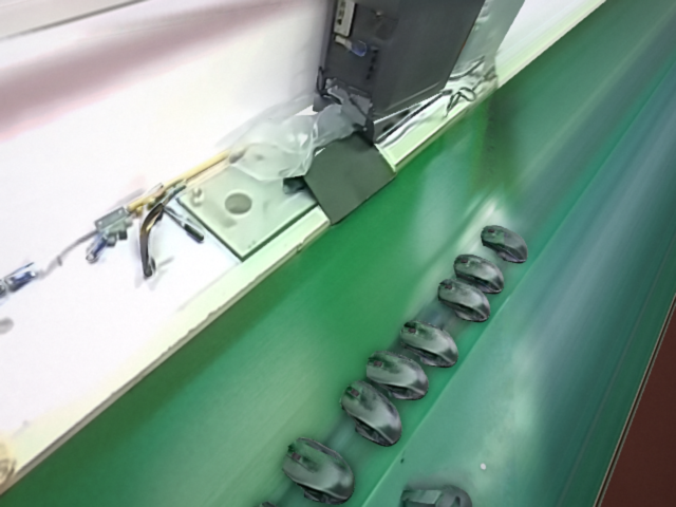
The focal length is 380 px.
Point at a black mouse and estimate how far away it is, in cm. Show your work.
Pixel: (465, 264)
Opposite edges: (456, 259), (503, 287)
Size in the image = √((503 − 456)² + (287 − 259)²) = 55 px
True size ≈ 11.6 cm
Distance = focal length × true size / size in the image = 380 × 11.6 / 55 = 80.1 cm
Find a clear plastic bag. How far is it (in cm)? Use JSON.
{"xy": [278, 155], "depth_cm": 86.0}
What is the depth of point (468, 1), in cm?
90.4
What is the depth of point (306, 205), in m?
0.843
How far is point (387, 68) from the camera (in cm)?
89.9
